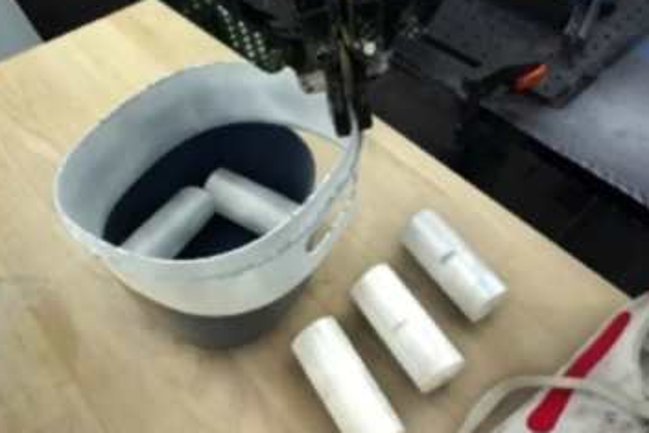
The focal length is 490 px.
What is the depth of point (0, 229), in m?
0.389
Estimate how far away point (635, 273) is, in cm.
132.7
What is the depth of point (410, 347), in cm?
29.7
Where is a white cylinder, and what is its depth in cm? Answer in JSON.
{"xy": [436, 354], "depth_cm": 29.2}
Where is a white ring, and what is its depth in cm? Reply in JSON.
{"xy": [159, 117], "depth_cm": 27.6}
